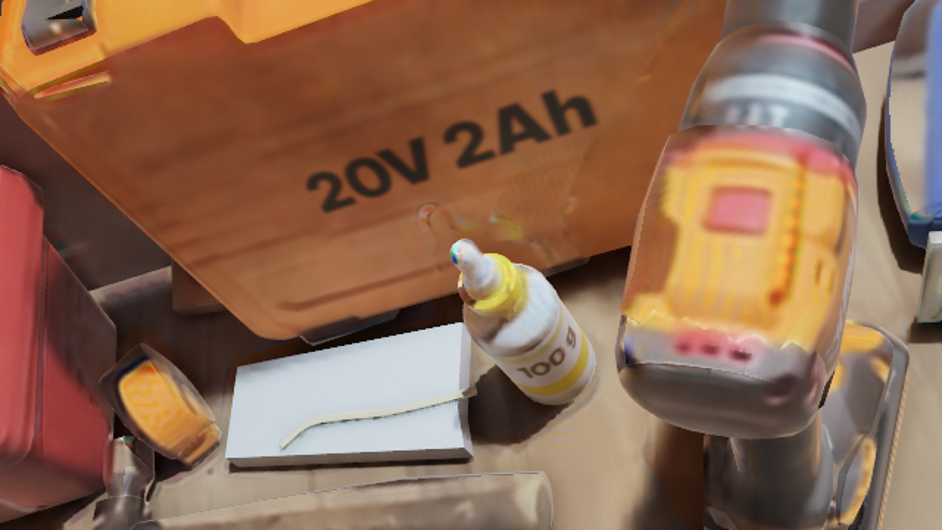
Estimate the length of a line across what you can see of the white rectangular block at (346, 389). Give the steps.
Real size ~ 6.6 cm
Edges: (345, 344), (350, 461)
Size in the image = sqrt((350 - 345)**2 + (461 - 344)**2) = 117 px
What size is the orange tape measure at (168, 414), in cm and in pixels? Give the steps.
Real size ~ 7.2 cm
Edges: (117, 360), (204, 453)
Size in the image = sqrt((204 - 117)**2 + (453 - 360)**2) = 127 px
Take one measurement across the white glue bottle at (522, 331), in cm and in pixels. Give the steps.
Real size ~ 4.2 cm
Edges: (490, 356), (562, 301)
Size in the image = sqrt((562 - 490)**2 + (356 - 301)**2) = 91 px
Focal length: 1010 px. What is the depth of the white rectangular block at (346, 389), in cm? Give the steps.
Depth = focal length * real size / size in the image = 1010 * 6.6 / 117 = 57.0 cm
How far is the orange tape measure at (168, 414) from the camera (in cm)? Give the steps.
Depth = focal length * real size / size in the image = 1010 * 7.2 / 127 = 57.3 cm
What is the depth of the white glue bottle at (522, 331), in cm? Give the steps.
Depth = focal length * real size / size in the image = 1010 * 4.2 / 91 = 46.6 cm
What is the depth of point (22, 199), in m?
0.555
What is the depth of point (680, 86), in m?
0.432
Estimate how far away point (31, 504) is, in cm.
58.3
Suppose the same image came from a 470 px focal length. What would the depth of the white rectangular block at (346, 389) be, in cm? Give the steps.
Depth = focal length * real size / size in the image = 470 * 6.6 / 117 = 26.5 cm
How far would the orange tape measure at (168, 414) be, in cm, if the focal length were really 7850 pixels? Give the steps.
Depth = focal length * real size / size in the image = 7850 * 7.2 / 127 = 445.0 cm
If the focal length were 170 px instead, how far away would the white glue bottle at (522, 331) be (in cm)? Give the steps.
Depth = focal length * real size / size in the image = 170 * 4.2 / 91 = 7.8 cm
